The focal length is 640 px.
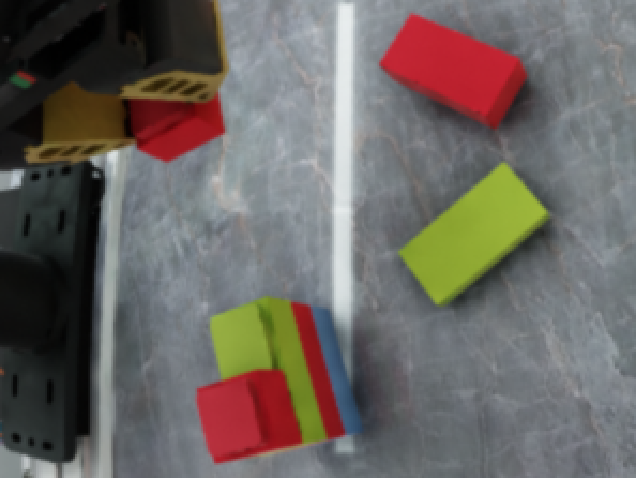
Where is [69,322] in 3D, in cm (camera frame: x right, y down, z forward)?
(-15.8, 5.5, 38.5)

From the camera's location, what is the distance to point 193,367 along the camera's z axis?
0.35 meters

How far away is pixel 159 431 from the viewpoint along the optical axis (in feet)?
1.18

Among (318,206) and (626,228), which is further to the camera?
(318,206)

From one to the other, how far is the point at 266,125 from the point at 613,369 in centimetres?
22.6

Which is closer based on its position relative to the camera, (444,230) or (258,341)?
(258,341)

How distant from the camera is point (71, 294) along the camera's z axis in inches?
15.30

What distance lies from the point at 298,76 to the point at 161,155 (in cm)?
12.7

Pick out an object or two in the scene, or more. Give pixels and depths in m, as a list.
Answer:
- wide red toy brick (491, 76): 0.275 m

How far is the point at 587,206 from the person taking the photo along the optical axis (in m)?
0.27

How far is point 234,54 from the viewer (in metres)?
0.39

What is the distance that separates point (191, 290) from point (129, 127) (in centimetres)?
13.7

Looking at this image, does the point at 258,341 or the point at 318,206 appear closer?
the point at 258,341

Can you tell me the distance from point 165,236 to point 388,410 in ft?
0.56

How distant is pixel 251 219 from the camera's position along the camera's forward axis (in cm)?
35.3

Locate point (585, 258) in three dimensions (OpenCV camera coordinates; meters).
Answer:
(0.117, 0.010, 0.263)

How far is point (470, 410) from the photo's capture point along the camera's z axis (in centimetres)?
27.7

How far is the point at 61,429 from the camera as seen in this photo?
0.37m
